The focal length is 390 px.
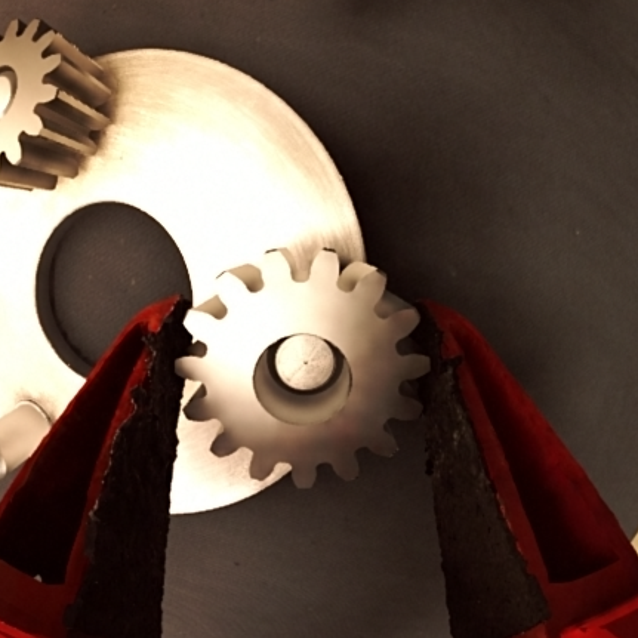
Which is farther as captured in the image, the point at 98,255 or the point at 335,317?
the point at 98,255

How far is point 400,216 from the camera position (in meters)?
0.10

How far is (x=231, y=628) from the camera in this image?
0.423 feet

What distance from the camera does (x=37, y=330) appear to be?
0.09 metres

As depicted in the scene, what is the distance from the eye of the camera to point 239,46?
87 mm

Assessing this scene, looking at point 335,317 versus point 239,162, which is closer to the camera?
point 335,317

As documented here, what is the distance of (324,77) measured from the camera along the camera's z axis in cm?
9.0

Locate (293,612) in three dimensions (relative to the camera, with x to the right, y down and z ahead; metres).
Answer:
(-0.009, 0.118, 0.127)

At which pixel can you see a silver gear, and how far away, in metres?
(231, 314), 0.059 metres

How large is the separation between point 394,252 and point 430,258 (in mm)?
10

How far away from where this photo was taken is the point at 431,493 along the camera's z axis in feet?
0.38

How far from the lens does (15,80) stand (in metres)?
0.06

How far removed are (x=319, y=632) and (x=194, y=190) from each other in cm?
17.4

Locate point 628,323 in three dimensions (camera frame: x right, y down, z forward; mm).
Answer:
(109, 5, 108)

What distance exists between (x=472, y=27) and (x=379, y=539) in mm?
168

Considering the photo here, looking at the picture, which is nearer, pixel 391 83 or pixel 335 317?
pixel 335 317

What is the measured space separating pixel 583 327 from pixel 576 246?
27 millimetres

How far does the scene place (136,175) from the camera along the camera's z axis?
0.283 feet
